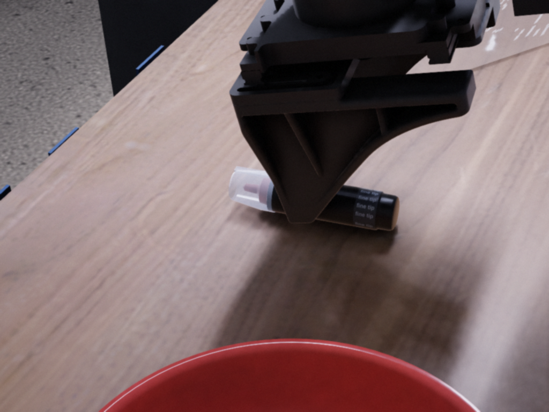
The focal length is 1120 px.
camera distance point <176, 15> minus point <468, 155>: 48.6 centimetres
camera distance point <94, 94> minus point <217, 391>: 184.2 centimetres
camera distance point <403, 187> minus point <138, 370>: 9.3 centimetres
point <237, 115> depth (from camera): 47.8 centimetres
